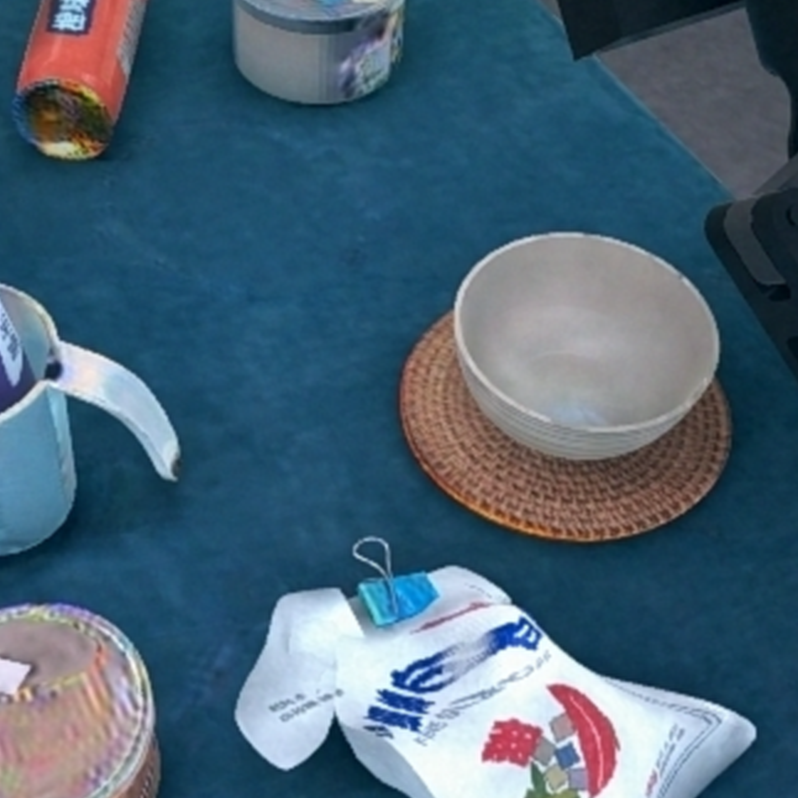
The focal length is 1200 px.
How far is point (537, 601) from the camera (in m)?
0.52
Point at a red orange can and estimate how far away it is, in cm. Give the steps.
Location: (67, 43)
Opposite edges: (27, 49), (128, 74)
Span in the image = sqrt((128 - 27)^2 + (74 - 49)^2) = 104 px
Real span ≈ 5.5 cm
Depth = focal length * real span / span in the image = 1200 * 5.5 / 104 = 63.5 cm
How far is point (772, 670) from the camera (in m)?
0.51
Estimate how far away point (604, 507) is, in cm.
54.2
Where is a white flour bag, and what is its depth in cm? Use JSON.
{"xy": [485, 712], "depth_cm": 43.1}
